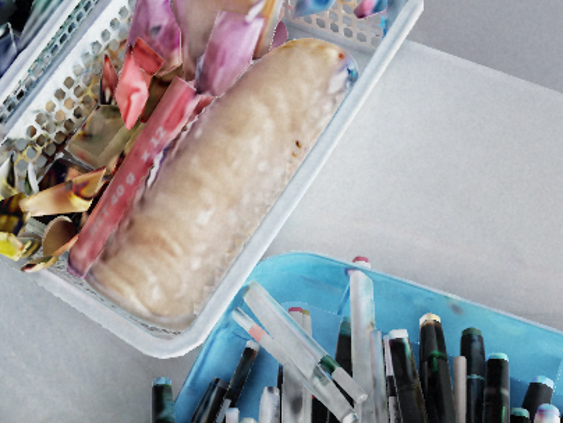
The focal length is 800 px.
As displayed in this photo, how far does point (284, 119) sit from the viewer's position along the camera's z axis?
592mm

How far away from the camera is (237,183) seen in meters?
0.572

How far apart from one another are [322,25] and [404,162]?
16.2cm

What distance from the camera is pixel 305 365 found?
54.1 cm

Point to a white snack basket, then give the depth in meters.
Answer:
(393, 16), 0.640 meters

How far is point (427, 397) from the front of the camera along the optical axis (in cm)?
50.3

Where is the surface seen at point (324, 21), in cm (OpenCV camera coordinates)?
(3.8, -17.0, 71.7)

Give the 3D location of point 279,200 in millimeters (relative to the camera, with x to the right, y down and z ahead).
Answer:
(-2, -8, 555)

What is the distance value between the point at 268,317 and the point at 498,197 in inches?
7.65

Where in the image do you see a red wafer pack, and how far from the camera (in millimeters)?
(155, 130), 617 millimeters

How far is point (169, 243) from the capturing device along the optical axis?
0.559 meters

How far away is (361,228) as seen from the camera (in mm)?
618

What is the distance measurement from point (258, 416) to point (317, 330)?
0.243 feet

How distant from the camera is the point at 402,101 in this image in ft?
2.170

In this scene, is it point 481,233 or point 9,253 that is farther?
point 481,233

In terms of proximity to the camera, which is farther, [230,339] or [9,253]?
[230,339]

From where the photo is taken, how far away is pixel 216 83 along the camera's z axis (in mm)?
620

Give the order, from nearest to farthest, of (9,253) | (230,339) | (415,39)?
(9,253), (230,339), (415,39)

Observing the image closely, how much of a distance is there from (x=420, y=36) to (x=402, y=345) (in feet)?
2.548
